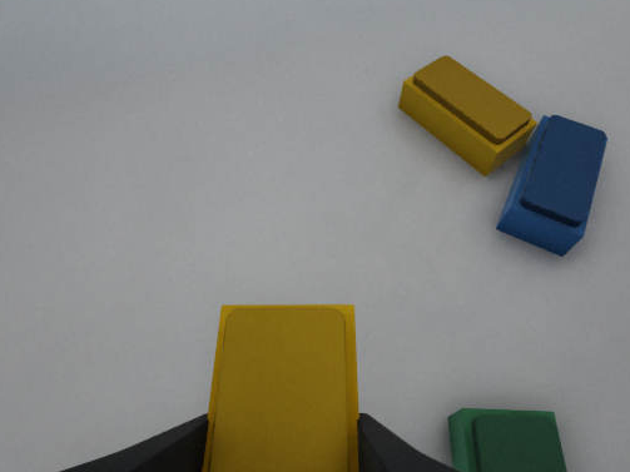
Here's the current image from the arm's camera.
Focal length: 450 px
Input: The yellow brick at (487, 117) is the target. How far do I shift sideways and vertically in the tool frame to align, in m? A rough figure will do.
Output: Right 0.09 m; up 0.08 m.
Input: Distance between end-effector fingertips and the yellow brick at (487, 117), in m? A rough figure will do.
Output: 0.18 m.
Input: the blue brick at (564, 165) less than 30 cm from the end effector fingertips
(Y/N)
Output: Y.
